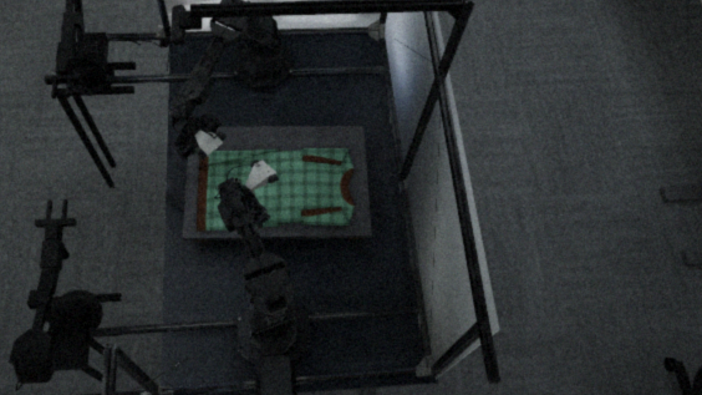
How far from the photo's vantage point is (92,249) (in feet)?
8.709

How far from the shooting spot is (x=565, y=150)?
306.1 cm

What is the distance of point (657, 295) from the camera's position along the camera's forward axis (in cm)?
279.9

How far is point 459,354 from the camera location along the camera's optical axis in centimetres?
153.9

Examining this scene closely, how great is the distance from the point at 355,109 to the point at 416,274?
61.1 centimetres

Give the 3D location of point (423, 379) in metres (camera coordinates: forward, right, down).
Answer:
(1.832, 0.203, 0.509)

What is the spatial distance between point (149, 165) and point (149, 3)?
3.073ft

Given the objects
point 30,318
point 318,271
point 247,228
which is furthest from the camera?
point 30,318

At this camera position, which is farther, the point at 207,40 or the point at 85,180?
the point at 85,180

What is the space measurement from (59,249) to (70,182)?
4.157 ft

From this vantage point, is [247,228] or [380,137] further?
[380,137]

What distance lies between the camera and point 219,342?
5.974ft

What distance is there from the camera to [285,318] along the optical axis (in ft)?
5.429

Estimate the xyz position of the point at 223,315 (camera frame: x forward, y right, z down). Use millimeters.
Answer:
(1852, -369, 341)

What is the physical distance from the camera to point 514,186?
9.702ft

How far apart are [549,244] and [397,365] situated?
1277mm

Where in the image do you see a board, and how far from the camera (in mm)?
(340, 133), 2040 mm

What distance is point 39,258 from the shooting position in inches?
103.08
